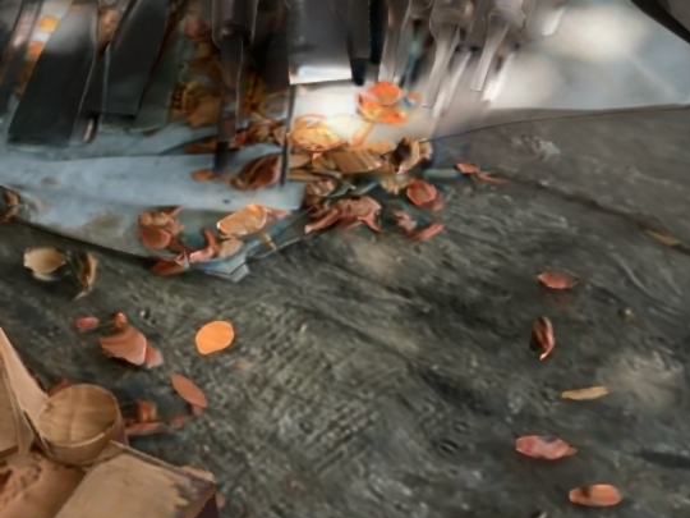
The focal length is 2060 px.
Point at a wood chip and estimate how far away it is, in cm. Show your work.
Position in the image: (36, 253)
Opposite edges: (24, 258), (67, 258)
Size in the image = 67 − 24 = 43 px
Actual size ≈ 2.2 cm
Depth = focal length × actual size ÷ size in the image = 2060 × 2.2 ÷ 43 = 105.4 cm
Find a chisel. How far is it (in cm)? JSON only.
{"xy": [238, 13], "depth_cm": 113.4}
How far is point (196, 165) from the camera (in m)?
1.09
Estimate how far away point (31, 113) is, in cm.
110.7
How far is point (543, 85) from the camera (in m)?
1.12
